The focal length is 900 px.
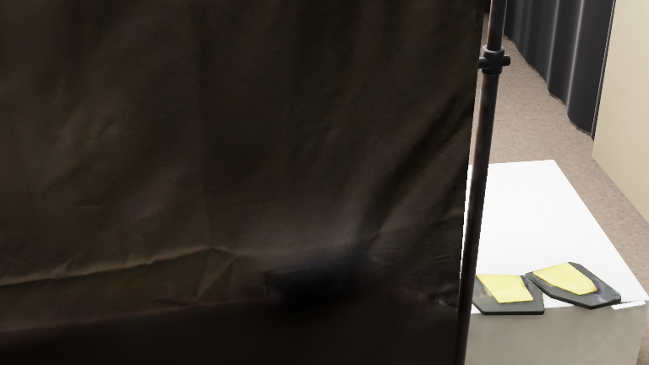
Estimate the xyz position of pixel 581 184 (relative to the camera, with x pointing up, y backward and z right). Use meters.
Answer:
(-0.007, -2.950, 0.846)

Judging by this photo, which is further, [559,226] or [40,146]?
[559,226]

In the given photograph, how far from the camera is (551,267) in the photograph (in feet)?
6.795

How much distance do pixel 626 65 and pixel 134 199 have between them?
206.4 centimetres

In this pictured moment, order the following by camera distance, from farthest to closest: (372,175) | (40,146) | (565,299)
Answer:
(565,299)
(372,175)
(40,146)

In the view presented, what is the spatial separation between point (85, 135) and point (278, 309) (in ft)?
1.157

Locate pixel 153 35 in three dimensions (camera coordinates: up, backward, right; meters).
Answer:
(0.164, -0.996, -0.190)

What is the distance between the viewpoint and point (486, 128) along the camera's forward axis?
1.175 meters

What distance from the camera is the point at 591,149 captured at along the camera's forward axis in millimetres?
3132

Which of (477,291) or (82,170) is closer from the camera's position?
(82,170)

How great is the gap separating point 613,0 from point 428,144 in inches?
78.36

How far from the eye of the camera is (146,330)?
3.944 ft

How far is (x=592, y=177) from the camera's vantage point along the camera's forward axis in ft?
9.796

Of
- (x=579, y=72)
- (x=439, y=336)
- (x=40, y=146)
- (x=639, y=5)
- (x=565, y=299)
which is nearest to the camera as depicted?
(x=40, y=146)

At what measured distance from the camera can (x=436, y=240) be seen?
1247 mm

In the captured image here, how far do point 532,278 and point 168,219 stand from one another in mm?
1152

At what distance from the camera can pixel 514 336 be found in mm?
2028

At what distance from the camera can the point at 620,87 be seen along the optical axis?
2.823 meters

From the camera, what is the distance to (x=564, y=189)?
2.368 meters

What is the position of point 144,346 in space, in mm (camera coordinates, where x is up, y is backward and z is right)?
(-223, -1217, -244)

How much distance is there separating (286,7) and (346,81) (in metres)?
0.127

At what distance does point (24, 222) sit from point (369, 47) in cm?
46.5

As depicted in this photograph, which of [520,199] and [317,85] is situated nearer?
[317,85]
